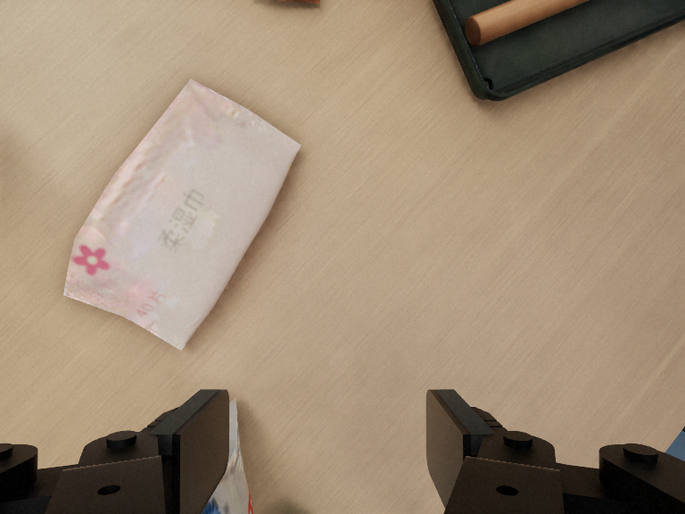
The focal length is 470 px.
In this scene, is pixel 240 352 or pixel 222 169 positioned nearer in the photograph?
pixel 222 169

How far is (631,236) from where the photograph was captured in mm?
421

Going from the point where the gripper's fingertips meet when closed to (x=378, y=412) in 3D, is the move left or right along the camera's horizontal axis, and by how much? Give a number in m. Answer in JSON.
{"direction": "right", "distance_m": 0.033}

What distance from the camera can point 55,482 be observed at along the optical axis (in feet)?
0.260

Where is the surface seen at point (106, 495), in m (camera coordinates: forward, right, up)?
(0.054, -0.027, -0.028)

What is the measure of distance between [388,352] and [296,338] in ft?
0.249

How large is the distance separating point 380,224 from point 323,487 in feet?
0.705

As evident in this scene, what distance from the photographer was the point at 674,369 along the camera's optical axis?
1.403 feet

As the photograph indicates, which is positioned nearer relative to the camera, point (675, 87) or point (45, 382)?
point (45, 382)

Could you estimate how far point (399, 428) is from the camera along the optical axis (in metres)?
0.383

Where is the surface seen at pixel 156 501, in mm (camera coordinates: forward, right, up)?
(53, -21, -28)

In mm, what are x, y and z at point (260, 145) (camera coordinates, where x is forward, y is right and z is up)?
(341, -59, 81)

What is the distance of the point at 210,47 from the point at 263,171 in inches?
4.46

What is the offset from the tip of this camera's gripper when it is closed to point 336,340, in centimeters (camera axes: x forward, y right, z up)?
(25.1, -0.1, -2.1)

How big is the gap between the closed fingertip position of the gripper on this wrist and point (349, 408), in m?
0.263

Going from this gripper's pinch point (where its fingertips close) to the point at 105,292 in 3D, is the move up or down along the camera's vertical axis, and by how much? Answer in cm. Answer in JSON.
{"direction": "up", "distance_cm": 2.2}

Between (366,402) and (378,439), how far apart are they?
0.032 metres

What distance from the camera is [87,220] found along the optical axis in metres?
0.325

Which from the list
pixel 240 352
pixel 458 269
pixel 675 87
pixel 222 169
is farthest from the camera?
pixel 675 87

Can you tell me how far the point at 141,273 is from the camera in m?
0.315

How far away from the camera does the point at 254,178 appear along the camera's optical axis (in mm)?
333

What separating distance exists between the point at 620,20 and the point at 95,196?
1.525ft

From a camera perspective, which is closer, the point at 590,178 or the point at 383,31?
the point at 383,31

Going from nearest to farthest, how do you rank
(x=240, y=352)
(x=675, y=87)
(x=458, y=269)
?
(x=240, y=352) < (x=458, y=269) < (x=675, y=87)

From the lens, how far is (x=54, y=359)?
0.340 metres

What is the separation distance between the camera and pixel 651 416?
0.423 meters

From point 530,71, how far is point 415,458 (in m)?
0.339
